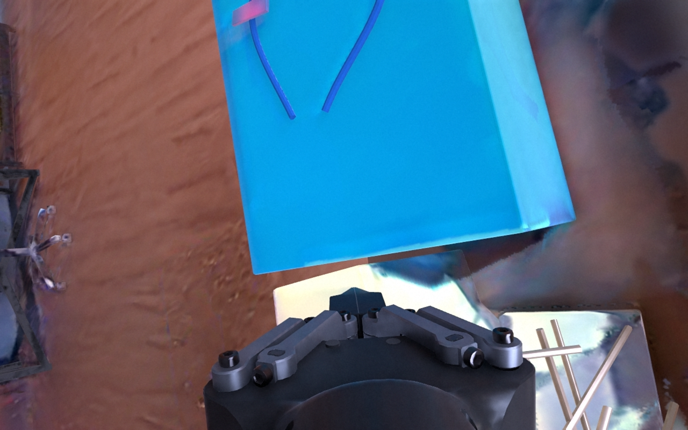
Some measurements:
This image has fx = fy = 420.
The straight-line distance between the blue cord at (257, 8) and the spot at pixel (287, 129) is 4.0 inches.
The Euclidean distance from the spot at pixel (325, 343) to the spot at pixel (390, 425) measures 2.5 inches.
Seen from the camera, of the spot at pixel (287, 129) and the spot at pixel (384, 372) the further one is the spot at pixel (287, 129).
The image puts the blue cord at (257, 8) at a depth of 12.9 inches.
The range from the camera to the spot at pixel (325, 343) is 5.4 inches.
The spot at pixel (337, 215) and the spot at pixel (617, 399) sit about 9.7 inches from each other.
Measured from the camera, the spot at pixel (617, 399) is 12.1 inches away.
